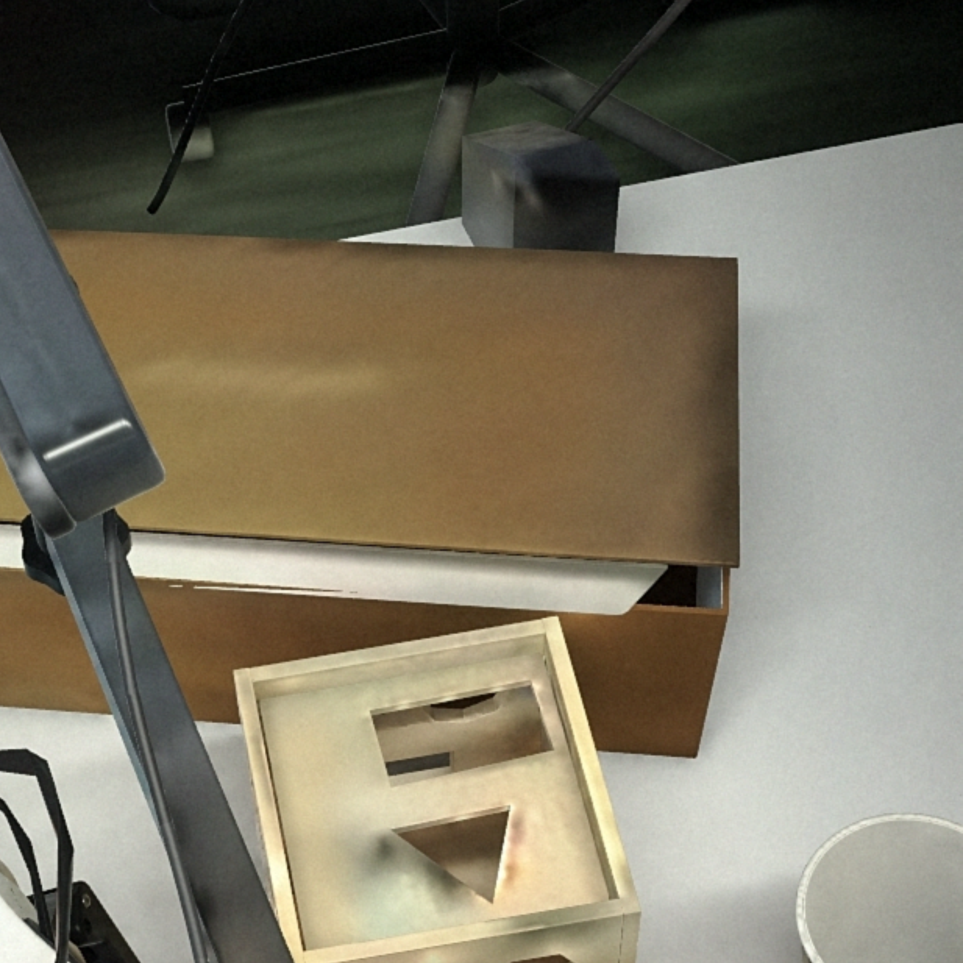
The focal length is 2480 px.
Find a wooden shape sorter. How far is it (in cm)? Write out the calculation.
Position in the image: (336, 831)
Endpoints: (282, 825), (575, 776)
Span in the image = sqrt((575 - 282)^2 + (825 - 776)^2) = 297 px
Real span ≈ 12.0 cm
Depth = focal length * real span / span in the image = 2480 * 12.0 / 297 = 100.2 cm
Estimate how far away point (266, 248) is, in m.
1.202
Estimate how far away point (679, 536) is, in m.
1.050
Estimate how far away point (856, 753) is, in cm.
114.4
